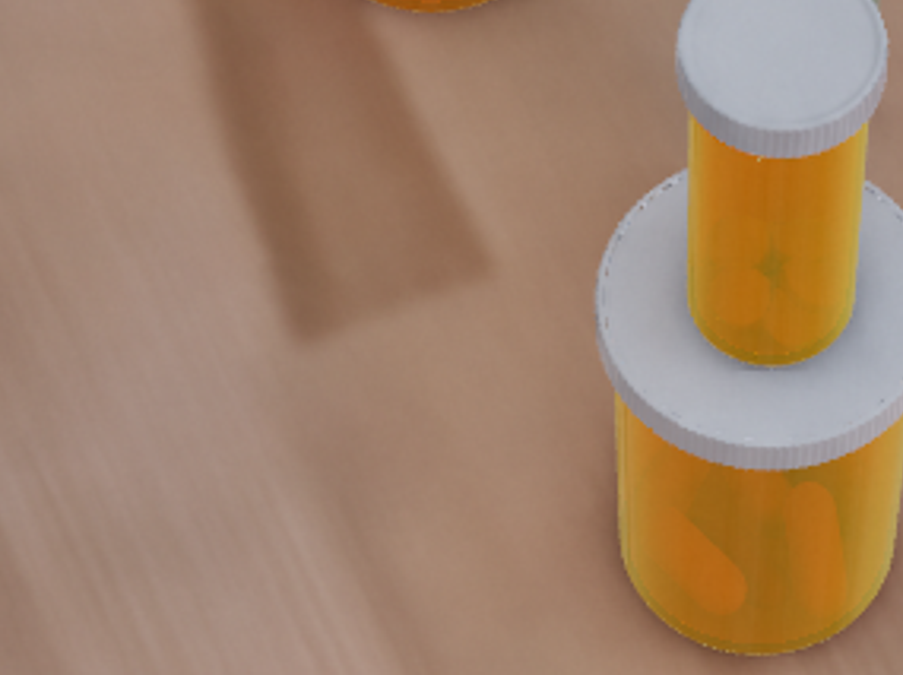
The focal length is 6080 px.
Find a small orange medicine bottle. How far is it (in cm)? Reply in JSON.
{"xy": [787, 217], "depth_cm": 76.6}
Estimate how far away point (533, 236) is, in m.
0.889
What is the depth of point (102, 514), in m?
0.863
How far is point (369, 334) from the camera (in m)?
0.879
